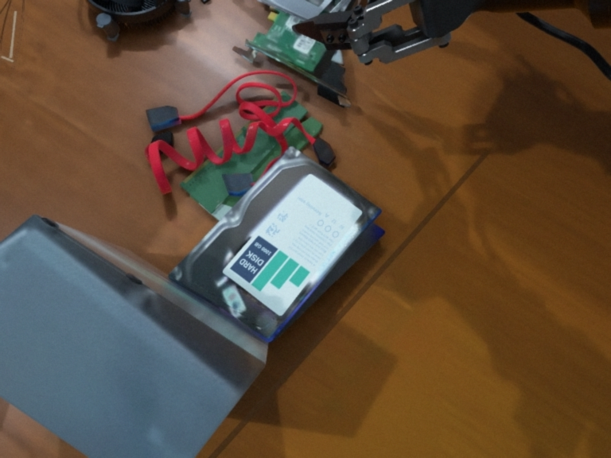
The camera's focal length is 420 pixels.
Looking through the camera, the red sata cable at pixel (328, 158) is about 15.3 inches away.
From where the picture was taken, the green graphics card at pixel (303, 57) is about 15.6 inches away.
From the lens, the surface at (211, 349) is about 8.2 inches away.
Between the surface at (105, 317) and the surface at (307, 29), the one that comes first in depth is the surface at (105, 317).
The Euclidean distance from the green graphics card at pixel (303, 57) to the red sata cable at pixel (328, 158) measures 3.9 inches.
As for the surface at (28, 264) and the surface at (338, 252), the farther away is the surface at (338, 252).
